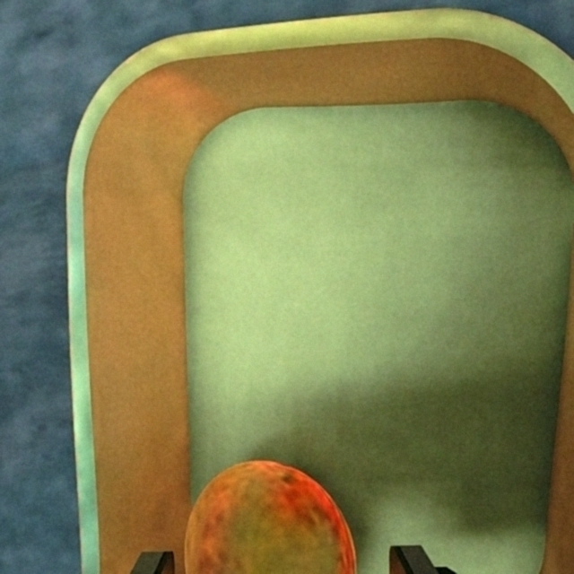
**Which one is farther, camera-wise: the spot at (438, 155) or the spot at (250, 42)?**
The spot at (438, 155)

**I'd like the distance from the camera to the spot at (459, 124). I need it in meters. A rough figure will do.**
0.17 metres

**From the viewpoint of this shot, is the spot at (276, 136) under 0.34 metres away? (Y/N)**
Y

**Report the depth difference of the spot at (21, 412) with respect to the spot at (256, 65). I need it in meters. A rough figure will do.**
0.09 metres

